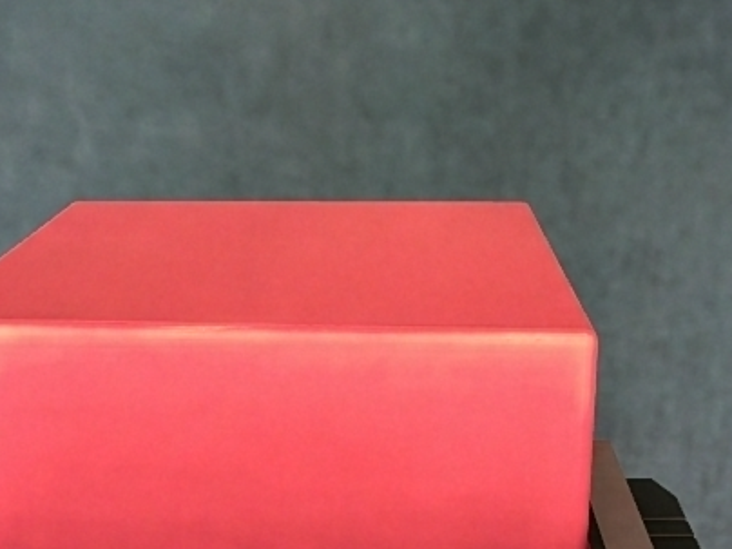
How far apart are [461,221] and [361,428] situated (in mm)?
56

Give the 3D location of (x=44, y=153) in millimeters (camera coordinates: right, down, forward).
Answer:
(-75, -28, 298)

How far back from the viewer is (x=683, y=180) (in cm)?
30.0

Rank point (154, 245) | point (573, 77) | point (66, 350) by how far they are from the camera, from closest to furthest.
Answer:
point (66, 350) → point (154, 245) → point (573, 77)

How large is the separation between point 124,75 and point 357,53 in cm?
5.3

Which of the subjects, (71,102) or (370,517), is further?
(71,102)

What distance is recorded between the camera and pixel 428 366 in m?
0.130

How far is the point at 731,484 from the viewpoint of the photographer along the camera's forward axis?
323 millimetres

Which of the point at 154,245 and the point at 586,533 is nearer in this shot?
the point at 586,533

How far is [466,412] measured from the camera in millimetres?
131

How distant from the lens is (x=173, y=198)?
0.301 metres

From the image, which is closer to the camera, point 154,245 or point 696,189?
point 154,245

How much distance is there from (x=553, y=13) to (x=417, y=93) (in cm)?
3.5

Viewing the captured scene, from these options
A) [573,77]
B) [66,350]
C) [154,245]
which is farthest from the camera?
[573,77]

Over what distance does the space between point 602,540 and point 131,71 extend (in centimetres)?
19.1

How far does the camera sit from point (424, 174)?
11.80 inches

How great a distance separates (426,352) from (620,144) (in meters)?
0.180

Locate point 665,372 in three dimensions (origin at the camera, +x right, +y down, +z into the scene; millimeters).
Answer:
(74, 24, 314)

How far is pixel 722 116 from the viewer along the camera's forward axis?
296mm

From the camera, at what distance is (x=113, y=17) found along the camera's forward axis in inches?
11.38

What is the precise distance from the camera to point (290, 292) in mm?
143

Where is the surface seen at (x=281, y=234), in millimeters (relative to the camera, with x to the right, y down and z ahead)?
(-11, -5, 173)
